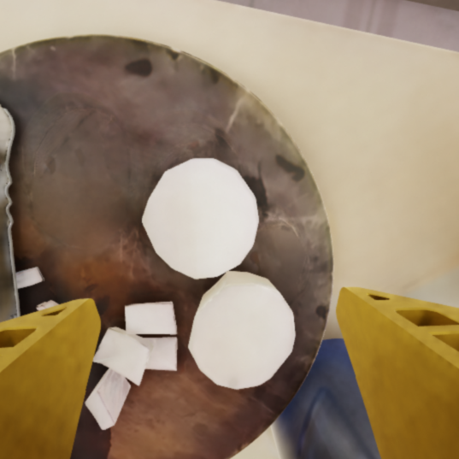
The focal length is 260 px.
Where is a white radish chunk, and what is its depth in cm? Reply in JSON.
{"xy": [108, 353], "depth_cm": 16.3}
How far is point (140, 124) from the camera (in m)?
0.17
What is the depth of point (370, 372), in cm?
7.5
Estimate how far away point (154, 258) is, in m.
0.18
